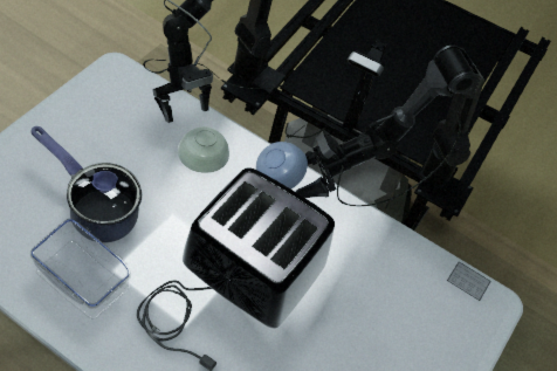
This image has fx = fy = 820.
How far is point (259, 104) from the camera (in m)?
2.229
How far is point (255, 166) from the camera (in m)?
2.021
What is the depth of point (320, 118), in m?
2.280
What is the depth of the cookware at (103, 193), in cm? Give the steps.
Real span ≈ 16.6 cm
Edges: (66, 193), (141, 193)
Span in the image = 141 - 66 = 75 px
Distance from the camera = focal length × real span / span in the image = 820 × 16.6 / 75 = 181.5 cm
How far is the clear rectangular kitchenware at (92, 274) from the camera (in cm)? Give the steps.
Real span ≈ 20.9 cm
Edges: (45, 235), (118, 296)
Span in the image = √((118 - 45)² + (296 - 235)²) = 95 px
Distance from the camera = focal length × real span / span in the image = 820 × 20.9 / 95 = 180.4 cm
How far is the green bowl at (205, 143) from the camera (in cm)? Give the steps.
Real span ≈ 12.7 cm
Edges: (178, 149), (229, 149)
Span in the image = 229 - 178 = 51 px
Distance from the camera = focal length × real span / span in the image = 820 × 12.7 / 51 = 204.2 cm
